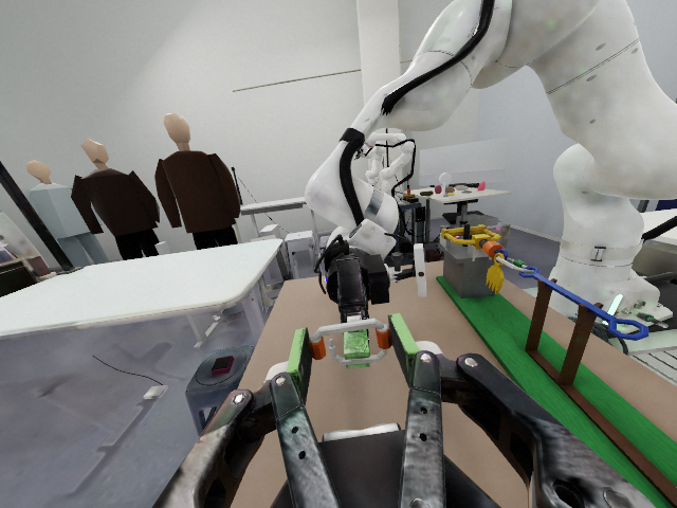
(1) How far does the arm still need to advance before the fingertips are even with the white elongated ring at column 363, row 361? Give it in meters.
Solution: roughly 0.022 m
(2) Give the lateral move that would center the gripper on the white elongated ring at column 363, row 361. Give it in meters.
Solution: 0.015 m to the right
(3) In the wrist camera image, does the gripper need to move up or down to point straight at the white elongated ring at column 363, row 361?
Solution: down
